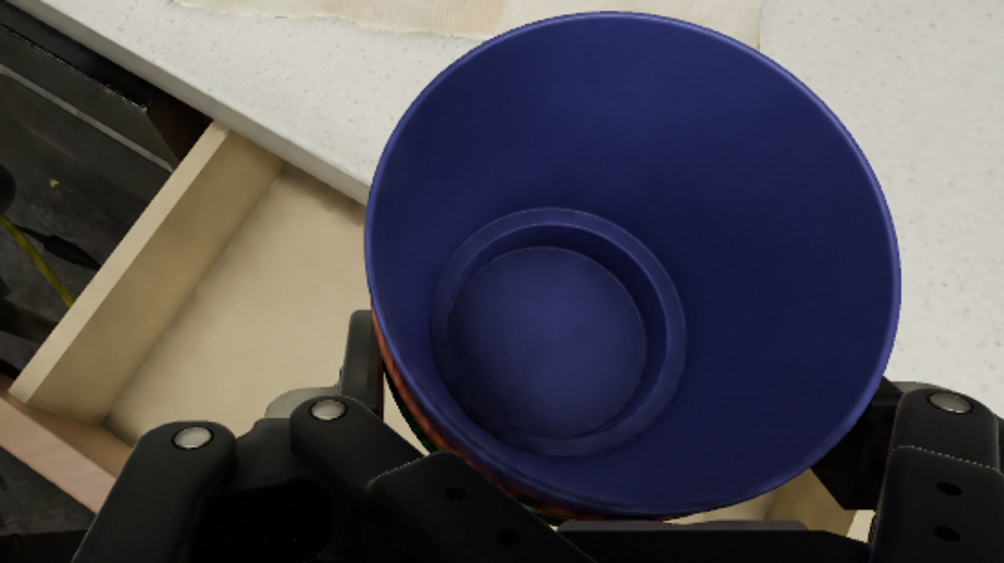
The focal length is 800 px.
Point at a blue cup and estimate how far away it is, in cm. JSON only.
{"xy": [703, 237], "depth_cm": 16.1}
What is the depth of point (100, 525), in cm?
9.3
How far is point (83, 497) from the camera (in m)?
0.360
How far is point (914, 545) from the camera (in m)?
0.081
